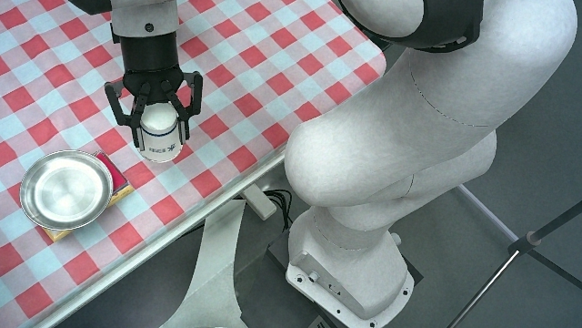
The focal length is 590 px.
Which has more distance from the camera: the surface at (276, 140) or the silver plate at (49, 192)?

the surface at (276, 140)

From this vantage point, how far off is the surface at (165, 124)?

86.5 cm

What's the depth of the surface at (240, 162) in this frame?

105.4 cm

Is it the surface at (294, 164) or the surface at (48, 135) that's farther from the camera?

the surface at (48, 135)

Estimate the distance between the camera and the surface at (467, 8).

37.1 cm

